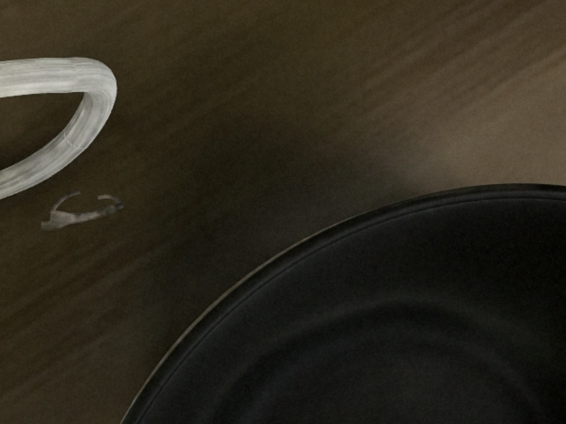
The photo places the point at <298, 369> at a depth of 263 mm.
Measured in 3D, the distance from the point at <199, 97> to the point at <458, 283> is 79 mm.
In camera coordinates, the point at <15, 207> has a depth of 251 mm.
The point at <236, 346> lies at roughly 242 mm from the camera.
The range from the camera to the point at <196, 191> is 258 mm.
